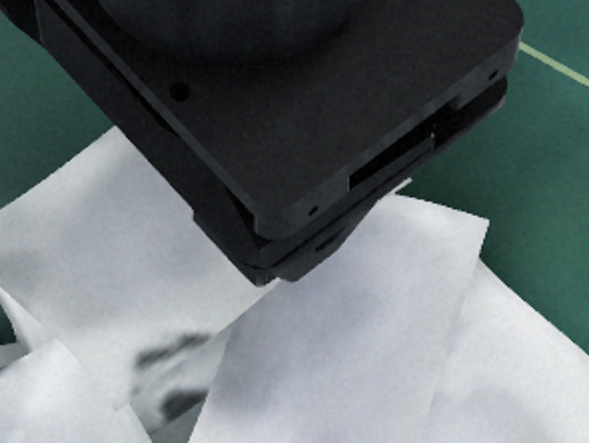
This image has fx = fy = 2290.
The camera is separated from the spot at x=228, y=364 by 22 inches.
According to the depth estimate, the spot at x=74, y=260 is 20 inches from the camera.
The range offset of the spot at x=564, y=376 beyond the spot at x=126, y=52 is 6 inches.
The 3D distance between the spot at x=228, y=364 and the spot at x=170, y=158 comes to 5 inches.
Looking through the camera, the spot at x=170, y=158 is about 17 inches away.
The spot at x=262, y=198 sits 16 inches from the camera.
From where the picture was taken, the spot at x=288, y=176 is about 16 inches away.
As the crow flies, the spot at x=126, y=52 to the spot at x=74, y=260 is 4 inches.
